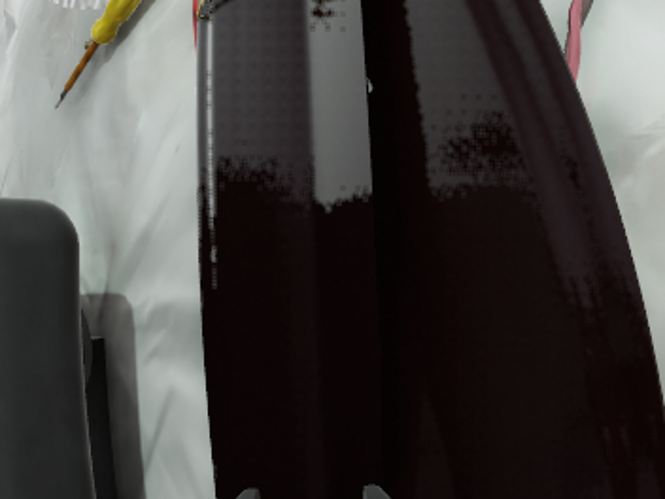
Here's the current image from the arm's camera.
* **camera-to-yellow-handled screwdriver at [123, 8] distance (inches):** 12
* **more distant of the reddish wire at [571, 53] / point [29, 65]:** point [29, 65]
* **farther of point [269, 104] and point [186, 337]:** point [186, 337]
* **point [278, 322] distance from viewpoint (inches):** 8
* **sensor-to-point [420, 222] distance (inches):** 6
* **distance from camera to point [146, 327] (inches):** 12
